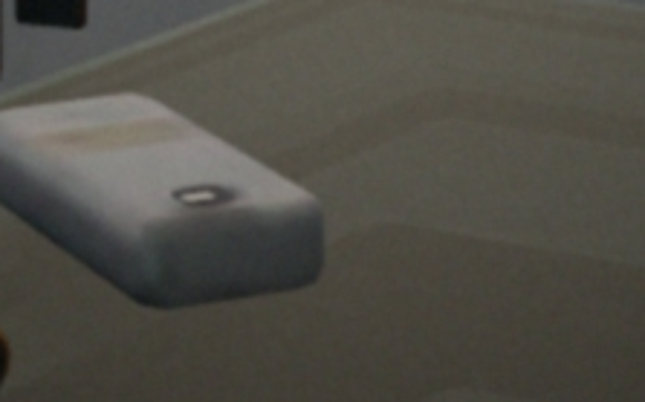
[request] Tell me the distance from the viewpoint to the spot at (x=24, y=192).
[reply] 1.39 m
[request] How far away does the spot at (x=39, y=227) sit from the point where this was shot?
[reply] 1.38 m
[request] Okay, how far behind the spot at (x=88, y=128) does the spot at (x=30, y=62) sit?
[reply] 0.46 m
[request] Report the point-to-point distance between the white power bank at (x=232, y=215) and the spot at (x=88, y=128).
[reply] 0.11 m
